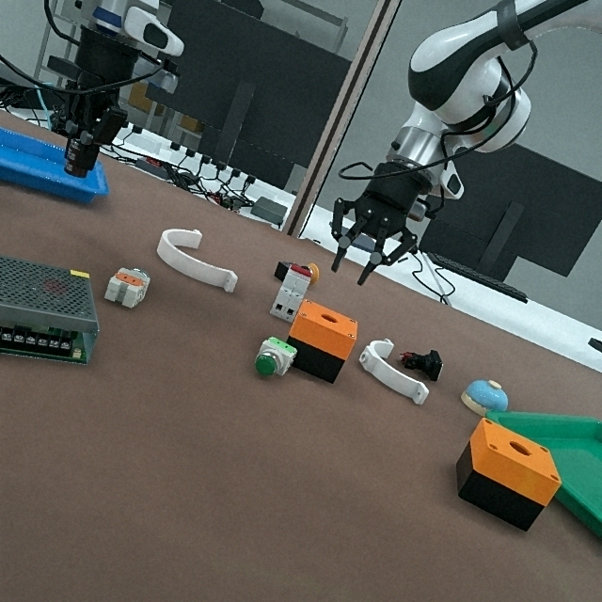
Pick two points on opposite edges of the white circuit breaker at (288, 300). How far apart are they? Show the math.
True size ≈ 8.0 cm
Opposite edges: (281, 317), (302, 269)
Size in the image = √((302 - 281)² + (317 - 269)²) = 52 px
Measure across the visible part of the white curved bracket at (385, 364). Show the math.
True size ≈ 9.6 cm
Opposite edges: (369, 344), (410, 397)
Size in the image = √((410 - 369)² + (397 - 344)²) = 67 px
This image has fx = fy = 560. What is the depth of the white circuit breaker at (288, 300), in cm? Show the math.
Distance = focal length · true size / size in the image = 560 · 8.0 / 52 = 86.2 cm
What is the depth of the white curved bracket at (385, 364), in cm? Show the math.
Distance = focal length · true size / size in the image = 560 · 9.6 / 67 = 80.2 cm
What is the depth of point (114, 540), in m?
0.353
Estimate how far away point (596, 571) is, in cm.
55.0
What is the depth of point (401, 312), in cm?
114.6
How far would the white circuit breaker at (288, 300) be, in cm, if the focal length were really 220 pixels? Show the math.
Distance = focal length · true size / size in the image = 220 · 8.0 / 52 = 33.8 cm
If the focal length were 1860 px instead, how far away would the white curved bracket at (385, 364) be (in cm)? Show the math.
Distance = focal length · true size / size in the image = 1860 · 9.6 / 67 = 266.5 cm
